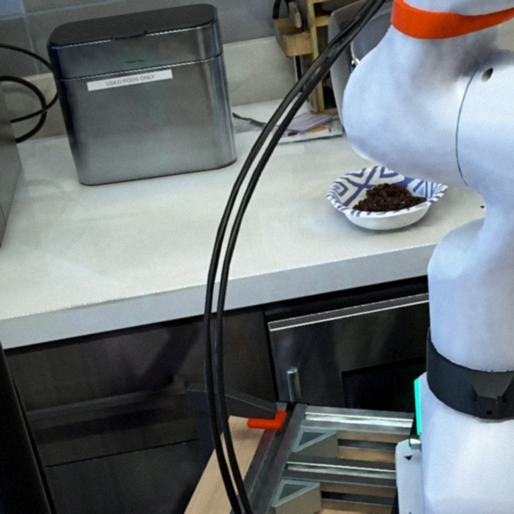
Verify: width of the metallic grey bin at x=113, y=67 > 0.5 feet? Format: JSON Answer: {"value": true}
